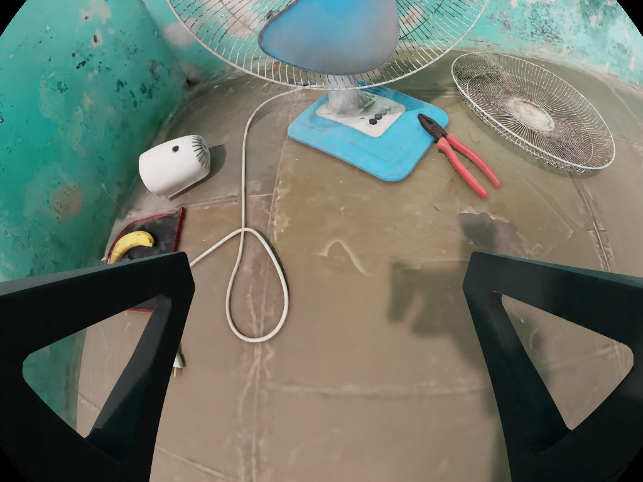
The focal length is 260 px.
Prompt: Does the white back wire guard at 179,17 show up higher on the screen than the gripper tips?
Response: Yes.

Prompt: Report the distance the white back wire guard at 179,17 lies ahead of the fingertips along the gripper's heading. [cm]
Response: That'd be 18.7 centimeters.

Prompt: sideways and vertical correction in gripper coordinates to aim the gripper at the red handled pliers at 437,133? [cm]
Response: Move 19.6 centimeters right and 3.7 centimeters up.

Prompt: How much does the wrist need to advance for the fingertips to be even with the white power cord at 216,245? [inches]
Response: Roughly 12.2 inches ahead of the tips.

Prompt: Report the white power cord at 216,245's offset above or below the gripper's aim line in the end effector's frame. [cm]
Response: Go 14.7 centimeters down.

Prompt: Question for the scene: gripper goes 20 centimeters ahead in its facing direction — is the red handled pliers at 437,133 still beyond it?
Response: yes

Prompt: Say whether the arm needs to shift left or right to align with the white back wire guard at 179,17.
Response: Left, judging by the image.

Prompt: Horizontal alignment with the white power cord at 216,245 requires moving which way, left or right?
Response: I'm going with left.

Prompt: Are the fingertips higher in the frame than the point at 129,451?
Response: Yes.

